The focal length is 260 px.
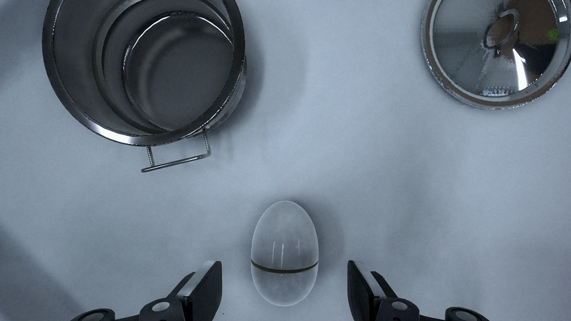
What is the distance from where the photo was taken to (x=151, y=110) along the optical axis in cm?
17.2

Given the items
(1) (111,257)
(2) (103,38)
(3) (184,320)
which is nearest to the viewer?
(3) (184,320)

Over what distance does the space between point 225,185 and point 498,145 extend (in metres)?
0.184

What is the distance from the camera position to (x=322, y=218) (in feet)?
0.561

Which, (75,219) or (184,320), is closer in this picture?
(184,320)

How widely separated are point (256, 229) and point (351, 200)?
67 mm

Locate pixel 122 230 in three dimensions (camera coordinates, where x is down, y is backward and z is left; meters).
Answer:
(0.047, -0.174, 0.110)

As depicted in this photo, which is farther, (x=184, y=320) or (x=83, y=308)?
(x=83, y=308)

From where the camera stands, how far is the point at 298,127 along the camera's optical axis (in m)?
0.171

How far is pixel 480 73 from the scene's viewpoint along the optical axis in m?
0.165

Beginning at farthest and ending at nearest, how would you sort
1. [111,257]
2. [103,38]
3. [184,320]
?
1. [111,257]
2. [103,38]
3. [184,320]

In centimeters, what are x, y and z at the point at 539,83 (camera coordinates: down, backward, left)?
(-5.0, -16.4, -16.6)

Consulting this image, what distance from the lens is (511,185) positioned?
0.167 meters

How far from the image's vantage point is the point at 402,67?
0.169 metres

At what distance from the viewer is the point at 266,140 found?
0.563 feet

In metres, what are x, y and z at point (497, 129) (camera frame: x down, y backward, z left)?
(-0.021, -0.168, -0.141)

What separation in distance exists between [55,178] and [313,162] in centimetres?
17.4

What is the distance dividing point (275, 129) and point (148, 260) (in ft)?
0.405

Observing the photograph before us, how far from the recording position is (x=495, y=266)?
0.168 meters

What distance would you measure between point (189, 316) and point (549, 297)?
0.229 meters

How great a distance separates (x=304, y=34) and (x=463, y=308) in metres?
0.165

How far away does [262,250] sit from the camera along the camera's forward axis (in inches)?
5.38
